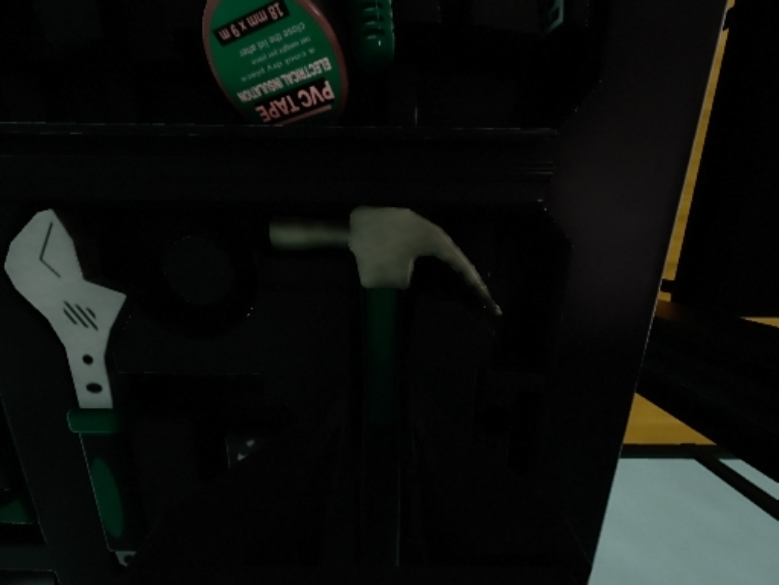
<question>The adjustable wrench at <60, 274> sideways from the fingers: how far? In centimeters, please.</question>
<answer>14.4 centimeters to the left</answer>
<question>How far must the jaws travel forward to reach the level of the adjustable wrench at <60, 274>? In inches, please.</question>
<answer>approx. 0.8 inches</answer>
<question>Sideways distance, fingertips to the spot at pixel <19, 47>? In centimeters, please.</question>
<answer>14.9 centimeters to the left</answer>
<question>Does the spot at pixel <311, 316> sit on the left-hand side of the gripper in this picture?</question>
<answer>yes</answer>
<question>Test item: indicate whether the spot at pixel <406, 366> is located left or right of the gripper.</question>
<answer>right</answer>
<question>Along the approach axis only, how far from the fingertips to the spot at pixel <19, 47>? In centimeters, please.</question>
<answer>approx. 4.5 centimeters</answer>
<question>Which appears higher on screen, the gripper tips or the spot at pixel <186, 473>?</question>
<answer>the gripper tips</answer>
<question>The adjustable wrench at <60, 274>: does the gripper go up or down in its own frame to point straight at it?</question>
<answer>up</answer>
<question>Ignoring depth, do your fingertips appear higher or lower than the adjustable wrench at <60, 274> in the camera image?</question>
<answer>lower</answer>
